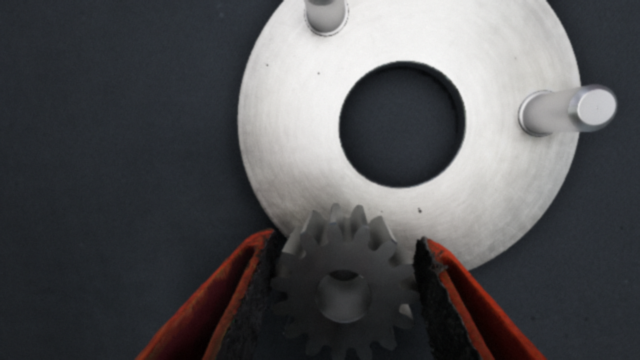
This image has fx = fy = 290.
Of the spot at <452, 173> and the planetary gear near <366, 312>, the shallower in depth is the planetary gear near <366, 312>.
Of the spot at <444, 351> and the spot at <157, 109>, the shallower in depth is the spot at <444, 351>.
The camera's distance to the spot at <64, 118> comes out to 0.139 metres.
The camera depth at the spot at <57, 39> is 0.134 metres.
The camera's distance to the spot at <637, 351> comes out to 0.134 metres.
The spot at <276, 108> is at a depth of 0.123 metres.
